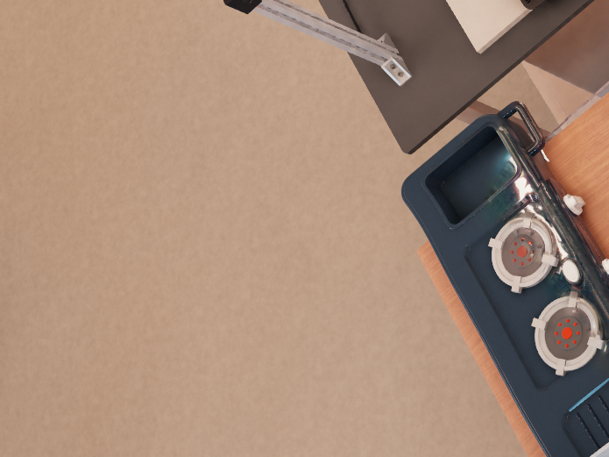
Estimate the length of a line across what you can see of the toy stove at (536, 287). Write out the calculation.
Actual size ≈ 16.9 cm
Endpoints: (473, 324), (601, 250)
Size in pixels = √((601 - 473)² + (324 - 250)²) = 148 px
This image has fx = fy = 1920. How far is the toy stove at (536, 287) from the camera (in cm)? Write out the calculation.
Depth = focal length × actual size / size in pixels = 1920 × 16.9 / 148 = 219.2 cm
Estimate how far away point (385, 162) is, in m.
3.209
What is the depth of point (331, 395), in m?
3.164
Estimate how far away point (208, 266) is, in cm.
334.5
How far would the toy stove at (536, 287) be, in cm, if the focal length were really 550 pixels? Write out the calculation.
Depth = focal length × actual size / size in pixels = 550 × 16.9 / 148 = 62.8 cm
